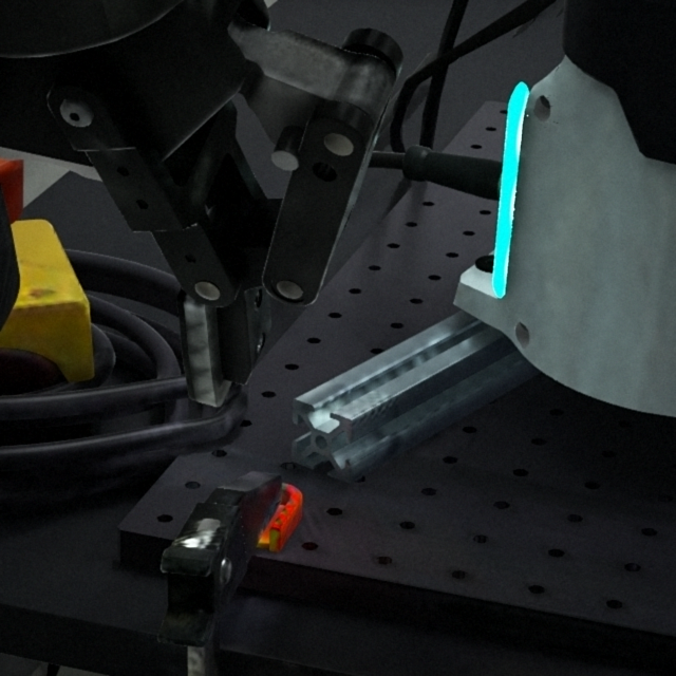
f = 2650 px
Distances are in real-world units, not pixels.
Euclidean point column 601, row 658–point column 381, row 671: 0.070m
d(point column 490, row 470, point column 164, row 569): 0.167m
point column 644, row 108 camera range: 0.858m
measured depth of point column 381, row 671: 0.819m
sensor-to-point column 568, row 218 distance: 0.899m
